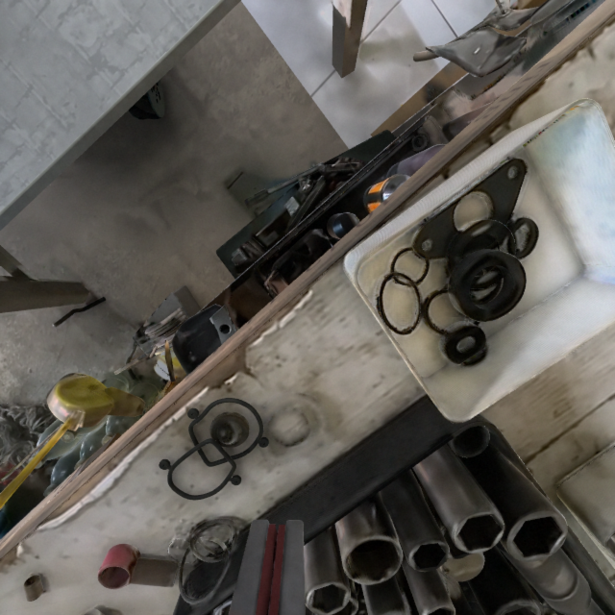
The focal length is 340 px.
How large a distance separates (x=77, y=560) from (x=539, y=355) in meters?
0.28

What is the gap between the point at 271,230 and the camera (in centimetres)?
70.8

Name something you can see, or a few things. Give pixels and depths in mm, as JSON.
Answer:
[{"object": "deep socket", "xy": [459, 517], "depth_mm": 150}, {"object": "flat black rubber seal", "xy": [471, 230], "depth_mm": 163}]

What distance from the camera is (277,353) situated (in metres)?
0.18

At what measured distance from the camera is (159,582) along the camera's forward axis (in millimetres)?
197

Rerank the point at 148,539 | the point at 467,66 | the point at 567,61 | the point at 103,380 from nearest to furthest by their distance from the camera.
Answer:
the point at 567,61 < the point at 148,539 < the point at 467,66 < the point at 103,380

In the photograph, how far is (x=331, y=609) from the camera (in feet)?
0.57

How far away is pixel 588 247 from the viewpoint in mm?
170

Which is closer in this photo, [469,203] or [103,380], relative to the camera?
[469,203]

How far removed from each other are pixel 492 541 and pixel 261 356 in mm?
138

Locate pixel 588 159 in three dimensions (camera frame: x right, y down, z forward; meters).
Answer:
(0.117, -0.062, 0.141)

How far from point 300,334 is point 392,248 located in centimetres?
6.5

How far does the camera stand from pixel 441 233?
16.6 centimetres

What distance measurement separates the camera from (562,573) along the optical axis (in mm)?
194

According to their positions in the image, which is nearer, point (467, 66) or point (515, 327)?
point (515, 327)

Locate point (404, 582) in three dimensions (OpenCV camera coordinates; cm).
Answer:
(5.4, 15.4, 18.9)

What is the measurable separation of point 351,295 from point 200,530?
16.7cm

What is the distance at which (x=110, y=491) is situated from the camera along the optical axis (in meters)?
0.19
